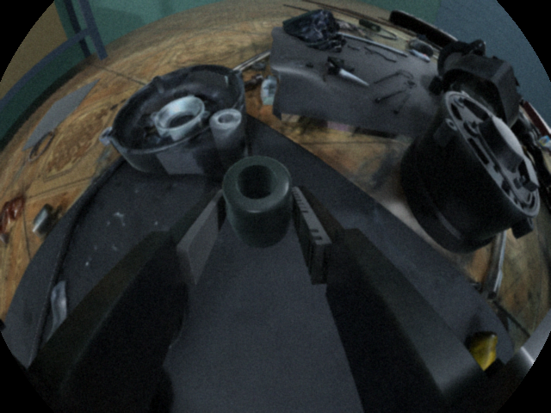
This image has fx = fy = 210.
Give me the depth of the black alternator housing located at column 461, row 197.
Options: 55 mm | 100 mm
100 mm
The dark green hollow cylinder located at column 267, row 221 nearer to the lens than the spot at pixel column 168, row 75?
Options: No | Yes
Yes
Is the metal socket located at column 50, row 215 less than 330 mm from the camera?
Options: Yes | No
Yes
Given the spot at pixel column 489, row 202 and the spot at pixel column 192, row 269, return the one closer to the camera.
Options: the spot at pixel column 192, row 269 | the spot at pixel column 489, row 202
the spot at pixel column 192, row 269
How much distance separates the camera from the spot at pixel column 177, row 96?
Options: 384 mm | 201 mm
201 mm
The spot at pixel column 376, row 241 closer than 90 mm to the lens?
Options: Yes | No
No
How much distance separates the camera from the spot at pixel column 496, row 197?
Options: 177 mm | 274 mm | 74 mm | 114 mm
74 mm
